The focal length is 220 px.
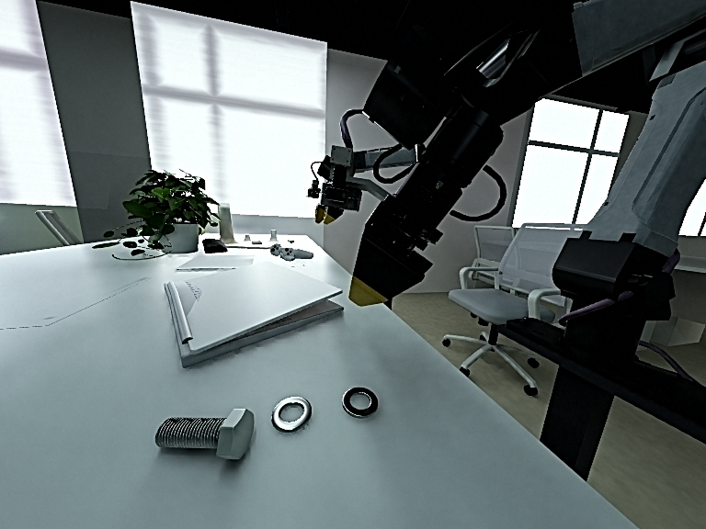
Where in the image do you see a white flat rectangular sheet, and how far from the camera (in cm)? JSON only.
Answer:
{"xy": [222, 263], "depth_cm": 82.7}

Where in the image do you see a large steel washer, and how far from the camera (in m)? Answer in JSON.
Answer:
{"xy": [354, 412], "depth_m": 0.209}

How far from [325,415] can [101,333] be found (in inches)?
14.68

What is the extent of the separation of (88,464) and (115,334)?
23.6 cm

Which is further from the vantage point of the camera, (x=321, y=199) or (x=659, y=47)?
(x=659, y=47)

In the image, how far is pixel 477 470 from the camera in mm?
168

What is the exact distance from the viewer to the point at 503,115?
0.20 meters

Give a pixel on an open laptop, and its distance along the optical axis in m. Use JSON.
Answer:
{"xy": [216, 316], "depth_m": 0.346}

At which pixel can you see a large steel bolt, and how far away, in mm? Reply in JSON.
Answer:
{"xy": [183, 431], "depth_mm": 169}

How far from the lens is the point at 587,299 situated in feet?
0.92

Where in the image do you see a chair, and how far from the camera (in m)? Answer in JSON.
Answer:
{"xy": [535, 266], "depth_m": 1.426}

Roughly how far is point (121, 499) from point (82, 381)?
0.567 feet

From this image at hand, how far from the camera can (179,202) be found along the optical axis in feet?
3.03

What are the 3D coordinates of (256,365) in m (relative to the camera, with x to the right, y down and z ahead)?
(-0.121, 0.127, 0.273)

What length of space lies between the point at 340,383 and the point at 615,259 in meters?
0.33

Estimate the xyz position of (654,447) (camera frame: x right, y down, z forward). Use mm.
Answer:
(1345, 819, 975)

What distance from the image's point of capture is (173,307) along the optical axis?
382mm

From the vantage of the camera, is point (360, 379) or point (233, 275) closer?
point (360, 379)

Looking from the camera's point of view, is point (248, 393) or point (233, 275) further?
point (233, 275)

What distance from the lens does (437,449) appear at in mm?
182

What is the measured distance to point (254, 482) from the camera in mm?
154

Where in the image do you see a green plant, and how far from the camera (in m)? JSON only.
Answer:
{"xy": [186, 233], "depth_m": 0.964}

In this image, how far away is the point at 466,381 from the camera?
0.864 ft
